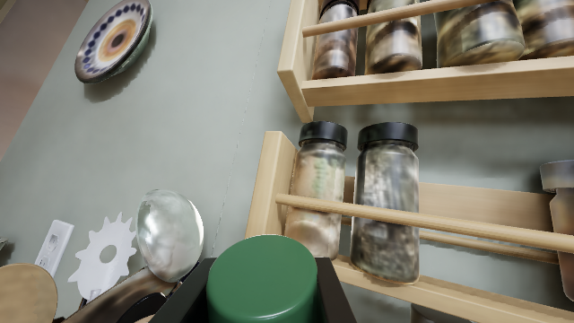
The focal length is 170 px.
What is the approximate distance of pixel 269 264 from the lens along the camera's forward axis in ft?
0.192

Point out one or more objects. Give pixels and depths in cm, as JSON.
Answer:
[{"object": "ladle", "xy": [172, 244], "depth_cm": 15.5}, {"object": "white pasta server", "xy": [117, 232], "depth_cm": 23.4}, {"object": "wooden spice shelf", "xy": [374, 86], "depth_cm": 15.6}, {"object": "spice jar", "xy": [472, 42], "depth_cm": 12.5}]

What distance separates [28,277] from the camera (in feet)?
0.513

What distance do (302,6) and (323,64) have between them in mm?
56

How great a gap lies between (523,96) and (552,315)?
0.152m

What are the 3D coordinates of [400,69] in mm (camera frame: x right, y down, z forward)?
(97, -78, 149)

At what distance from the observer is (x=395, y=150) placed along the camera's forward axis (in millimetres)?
122

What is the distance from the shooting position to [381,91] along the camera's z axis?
0.161 metres

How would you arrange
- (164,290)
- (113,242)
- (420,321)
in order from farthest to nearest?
(113,242), (164,290), (420,321)

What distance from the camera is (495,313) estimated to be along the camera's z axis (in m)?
0.093

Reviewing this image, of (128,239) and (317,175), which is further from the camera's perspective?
(128,239)

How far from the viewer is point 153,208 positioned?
0.158 m

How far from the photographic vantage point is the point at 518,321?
0.090 meters

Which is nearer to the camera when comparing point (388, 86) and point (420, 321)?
point (420, 321)

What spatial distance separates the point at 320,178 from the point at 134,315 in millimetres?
190

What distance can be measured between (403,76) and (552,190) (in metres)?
0.155

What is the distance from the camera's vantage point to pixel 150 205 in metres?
0.159

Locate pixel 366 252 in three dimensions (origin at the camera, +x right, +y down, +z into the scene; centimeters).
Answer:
(5.2, 6.0, 11.5)
